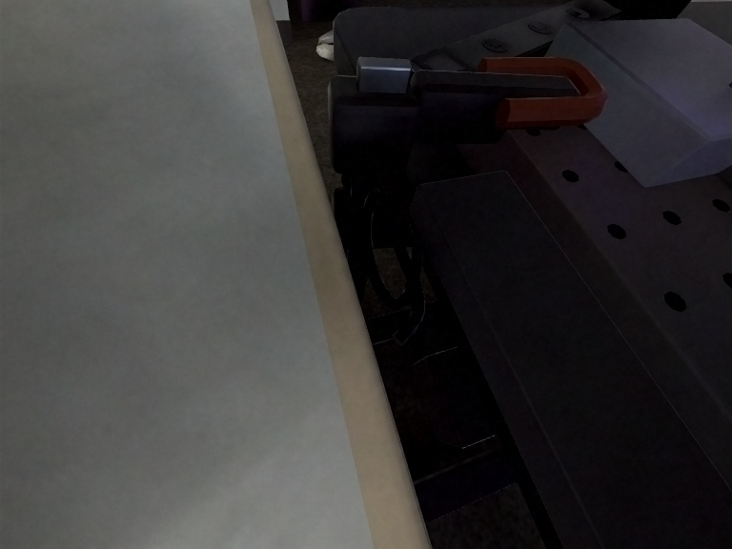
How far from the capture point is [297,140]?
9.5 centimetres

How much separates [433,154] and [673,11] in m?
0.26

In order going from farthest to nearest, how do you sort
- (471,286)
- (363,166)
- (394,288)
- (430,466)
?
(394,288), (430,466), (363,166), (471,286)

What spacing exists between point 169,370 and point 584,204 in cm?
13.0

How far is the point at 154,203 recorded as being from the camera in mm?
78

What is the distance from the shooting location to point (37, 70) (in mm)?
99

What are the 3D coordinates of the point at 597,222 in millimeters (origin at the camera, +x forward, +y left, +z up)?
(88, -76, 17)

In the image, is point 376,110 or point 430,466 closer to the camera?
point 376,110

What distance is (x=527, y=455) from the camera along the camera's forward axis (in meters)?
0.07

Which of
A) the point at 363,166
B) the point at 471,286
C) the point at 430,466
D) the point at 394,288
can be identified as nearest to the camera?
the point at 471,286

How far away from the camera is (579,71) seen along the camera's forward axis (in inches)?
3.99

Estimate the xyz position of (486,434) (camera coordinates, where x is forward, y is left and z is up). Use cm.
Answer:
(52.3, -23.7, -31.4)

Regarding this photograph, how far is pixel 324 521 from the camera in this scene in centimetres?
5.0

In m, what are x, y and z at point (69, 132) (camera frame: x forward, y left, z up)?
(0.087, 0.097, 0.046)

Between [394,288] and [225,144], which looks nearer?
[225,144]

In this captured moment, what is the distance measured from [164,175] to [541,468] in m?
0.14

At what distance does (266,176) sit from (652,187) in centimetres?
13.8

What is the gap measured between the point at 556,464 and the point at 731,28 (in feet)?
1.47

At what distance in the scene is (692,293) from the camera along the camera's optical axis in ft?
0.26

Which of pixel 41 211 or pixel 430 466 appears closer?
pixel 41 211

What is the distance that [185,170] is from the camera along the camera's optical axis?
8.4 cm

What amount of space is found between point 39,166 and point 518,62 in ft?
0.54

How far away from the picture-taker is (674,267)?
8.2 cm
